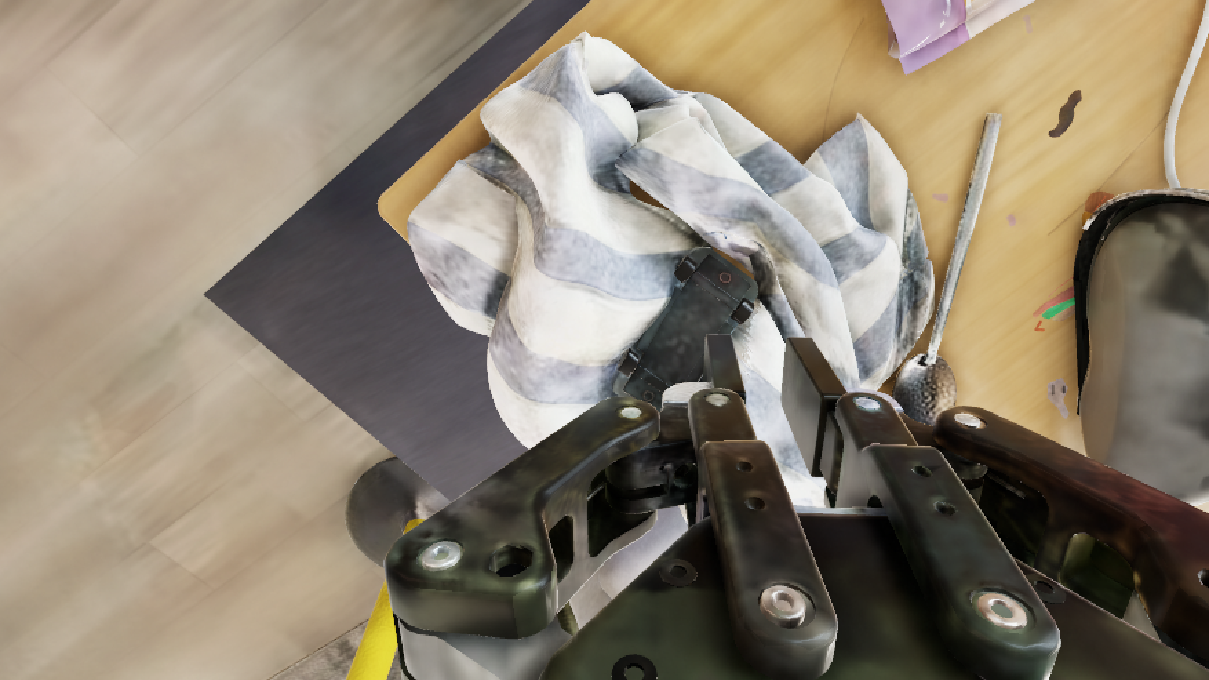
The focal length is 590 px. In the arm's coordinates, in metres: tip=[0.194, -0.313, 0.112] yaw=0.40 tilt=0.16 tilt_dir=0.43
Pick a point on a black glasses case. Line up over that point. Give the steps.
Black glasses case: pixel (1158, 373)
Going straight down, the gripper lands at: (709, 303)
Offset right in the picture ≈ 0.198 m
Offset up in the picture ≈ -0.034 m
Picture right, in the arm's axes = (cos(yaw), sin(yaw)) = (cos(0.40), sin(0.40)) = (0.921, 0.389)
Picture up, in the arm's axes = (-sin(yaw), cos(yaw)) = (-0.389, 0.921)
Move = offset right × picture right + offset up × picture up = 0.198 × (0.921, 0.389) + (-0.034) × (-0.389, 0.921) = (0.196, 0.046) m
Target = tip + move = (0.194, -0.313) + (0.196, 0.046) = (0.390, -0.267) m
Distance to move = √(0.196² + 0.046²) = 0.201 m
Lined up before the move (within 0.02 m)? 0.201 ≥ 0.02, so no
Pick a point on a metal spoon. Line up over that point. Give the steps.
Metal spoon: pixel (914, 384)
Going straight down, the gripper lands at: (709, 303)
Offset right in the picture ≈ 0.120 m
Offset up in the picture ≈ -0.062 m
Picture right, in the arm's axes = (cos(yaw), sin(yaw)) = (cos(0.40), sin(0.40)) = (0.921, 0.389)
Picture up, in the arm's axes = (-sin(yaw), cos(yaw)) = (-0.389, 0.921)
Move = offset right × picture right + offset up × picture up = 0.120 × (0.921, 0.389) + (-0.062) × (-0.389, 0.921) = (0.135, -0.010) m
Target = tip + move = (0.194, -0.313) + (0.135, -0.010) = (0.329, -0.323) m
Distance to move = √(0.135² + (-0.010)²) = 0.135 m
Lined up before the move (within 0.02 m)? 0.135 ≥ 0.02, so no
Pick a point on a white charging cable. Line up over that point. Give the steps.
White charging cable: pixel (1206, 26)
Going straight down, the gripper lands at: (709, 303)
Offset right in the picture ≈ 0.217 m
Offset up in the picture ≈ 0.105 m
Picture right, in the arm's axes = (cos(yaw), sin(yaw)) = (cos(0.40), sin(0.40)) = (0.921, 0.389)
Picture up, in the arm's axes = (-sin(yaw), cos(yaw)) = (-0.389, 0.921)
Move = offset right × picture right + offset up × picture up = 0.217 × (0.921, 0.389) + 0.105 × (-0.389, 0.921) = (0.159, 0.181) m
Target = tip + move = (0.194, -0.313) + (0.159, 0.181) = (0.353, -0.132) m
Distance to move = √(0.159² + 0.181²) = 0.241 m
Lined up before the move (within 0.02 m)? 0.241 ≥ 0.02, so no
